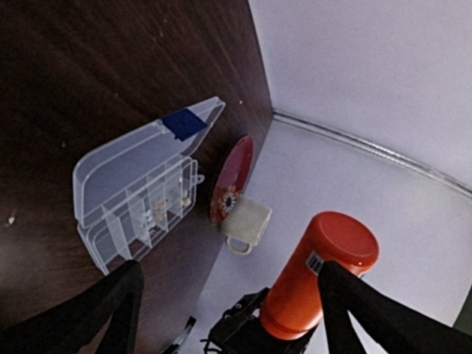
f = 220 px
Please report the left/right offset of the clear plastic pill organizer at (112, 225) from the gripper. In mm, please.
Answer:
Best guess: 88 mm left.
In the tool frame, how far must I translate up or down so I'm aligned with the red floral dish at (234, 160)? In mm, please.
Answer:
Move 59 mm down.
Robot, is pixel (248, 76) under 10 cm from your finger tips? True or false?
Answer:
False
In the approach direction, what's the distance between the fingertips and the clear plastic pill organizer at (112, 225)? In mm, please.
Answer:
Roughly 50 mm.
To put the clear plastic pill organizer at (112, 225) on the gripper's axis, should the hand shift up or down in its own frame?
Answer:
Move the gripper down.
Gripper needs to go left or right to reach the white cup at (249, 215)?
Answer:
It's right for the white cup at (249, 215).
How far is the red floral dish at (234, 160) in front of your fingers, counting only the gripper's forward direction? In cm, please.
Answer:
27.3 cm more.
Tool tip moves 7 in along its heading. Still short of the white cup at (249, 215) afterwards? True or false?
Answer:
True
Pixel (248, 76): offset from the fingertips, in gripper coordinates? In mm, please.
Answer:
In the gripper's frame, the offset from the fingertips to pixel (248, 76) is 27 mm right, 79 mm up and 278 mm forward.
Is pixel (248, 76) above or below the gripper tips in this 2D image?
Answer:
In the 2D image, pixel (248, 76) is above the gripper tips.
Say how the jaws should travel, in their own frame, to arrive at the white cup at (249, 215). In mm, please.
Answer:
Go 40 mm right, 187 mm down and 289 mm forward.
